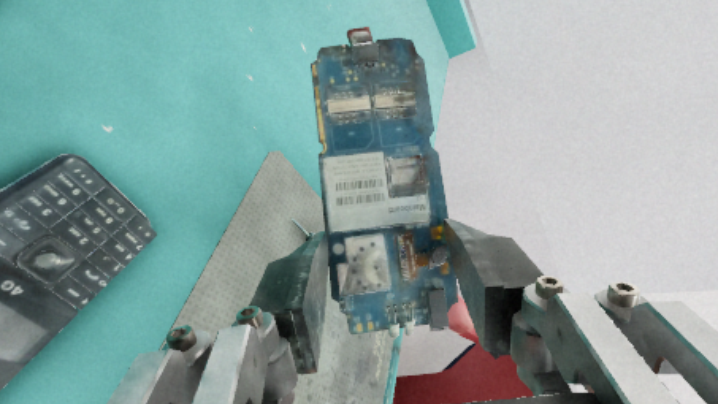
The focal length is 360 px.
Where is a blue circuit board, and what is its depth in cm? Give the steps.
Location: (382, 105)
Endpoints: (360, 26), (399, 328)
Size in pixels = sqrt((399 - 360)^2 + (328 - 26)^2) = 305 px
Physical size: about 12.2 cm
Depth = focal length * physical size / size in pixels = 360 * 12.2 / 305 = 14.4 cm
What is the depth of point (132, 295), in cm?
20.0
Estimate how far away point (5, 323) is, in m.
0.145
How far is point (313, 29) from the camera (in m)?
0.389
